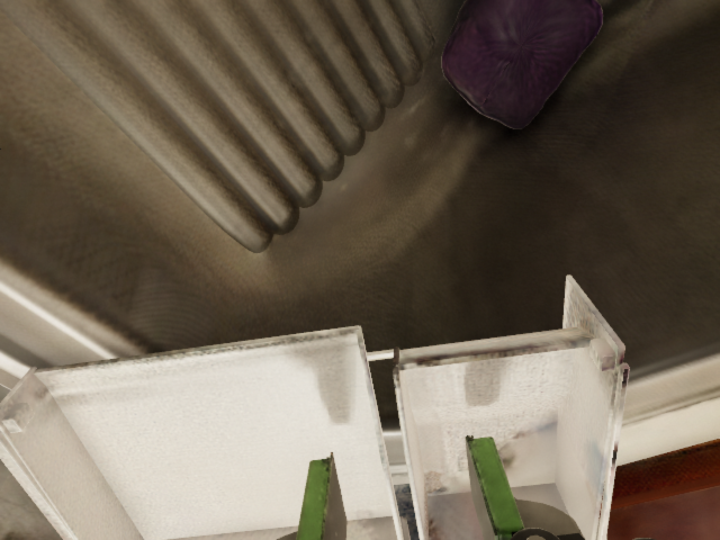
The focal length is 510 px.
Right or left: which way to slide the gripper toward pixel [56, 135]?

left

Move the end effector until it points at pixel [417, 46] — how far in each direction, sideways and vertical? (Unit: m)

right by 0.014; up by 0.144

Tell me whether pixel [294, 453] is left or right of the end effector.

left

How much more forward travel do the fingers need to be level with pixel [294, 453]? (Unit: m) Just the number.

0.021

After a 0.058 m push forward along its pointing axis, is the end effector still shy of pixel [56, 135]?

No.

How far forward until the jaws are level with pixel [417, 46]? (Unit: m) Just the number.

0.154

